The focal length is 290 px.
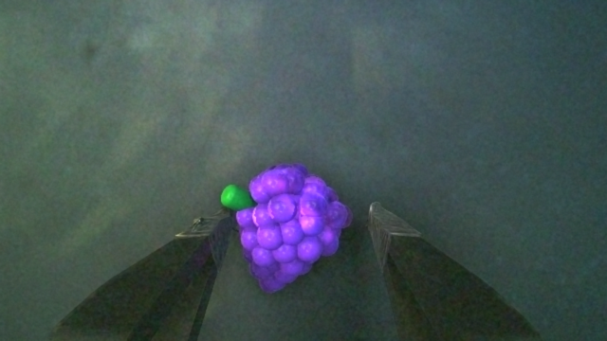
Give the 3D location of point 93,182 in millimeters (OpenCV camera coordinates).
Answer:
(-115, 7, 162)

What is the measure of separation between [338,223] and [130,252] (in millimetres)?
121

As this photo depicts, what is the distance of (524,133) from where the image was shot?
0.162m

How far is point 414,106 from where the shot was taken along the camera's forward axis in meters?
0.161

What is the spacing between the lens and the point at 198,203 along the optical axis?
0.535ft

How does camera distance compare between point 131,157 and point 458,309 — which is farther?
point 131,157

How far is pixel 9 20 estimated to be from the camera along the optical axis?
0.156 meters

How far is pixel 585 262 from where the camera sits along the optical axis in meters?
0.167

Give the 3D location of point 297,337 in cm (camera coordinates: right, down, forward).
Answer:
(-0.4, 9.6, 16.8)

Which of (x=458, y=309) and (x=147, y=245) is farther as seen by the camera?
(x=147, y=245)

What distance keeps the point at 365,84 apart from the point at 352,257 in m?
0.096

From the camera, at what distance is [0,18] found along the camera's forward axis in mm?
156

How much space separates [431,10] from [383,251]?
129 mm

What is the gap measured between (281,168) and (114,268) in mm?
117

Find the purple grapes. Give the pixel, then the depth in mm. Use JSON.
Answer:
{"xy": [285, 231], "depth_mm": 116}

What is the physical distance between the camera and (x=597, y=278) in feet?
0.549

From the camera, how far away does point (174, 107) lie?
0.524 ft
